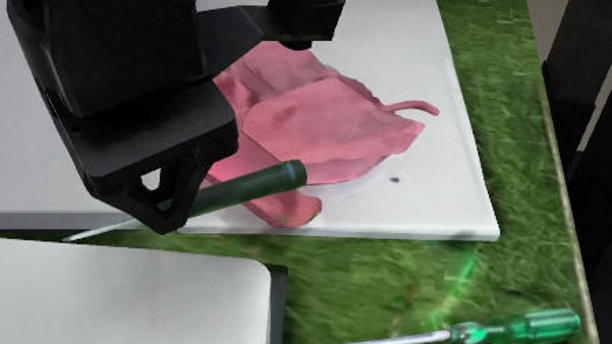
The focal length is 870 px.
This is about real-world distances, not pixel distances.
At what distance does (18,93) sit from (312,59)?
213mm

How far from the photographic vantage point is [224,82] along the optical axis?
0.620 meters

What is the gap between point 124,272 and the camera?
0.501 meters

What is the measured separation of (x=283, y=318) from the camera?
51.5 centimetres

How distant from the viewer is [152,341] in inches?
18.43

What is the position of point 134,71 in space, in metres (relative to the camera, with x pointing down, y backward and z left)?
(-0.038, -0.334, 0.065)

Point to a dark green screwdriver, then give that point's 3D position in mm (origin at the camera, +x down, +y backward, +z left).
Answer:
(279, 176), at (3, -471, 14)

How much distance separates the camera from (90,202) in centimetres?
54.0

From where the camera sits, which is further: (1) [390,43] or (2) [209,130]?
(1) [390,43]

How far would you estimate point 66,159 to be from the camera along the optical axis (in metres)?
0.565

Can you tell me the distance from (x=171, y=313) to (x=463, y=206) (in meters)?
0.233

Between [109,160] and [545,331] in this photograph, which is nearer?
[109,160]

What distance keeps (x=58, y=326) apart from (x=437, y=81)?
380 millimetres

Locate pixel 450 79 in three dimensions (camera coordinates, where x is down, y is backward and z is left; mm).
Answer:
(-75, -720, -118)

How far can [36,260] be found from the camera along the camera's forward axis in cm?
50.0

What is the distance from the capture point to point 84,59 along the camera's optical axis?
0.319 meters

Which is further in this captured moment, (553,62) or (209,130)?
(553,62)

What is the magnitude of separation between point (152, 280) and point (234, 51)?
0.174 metres
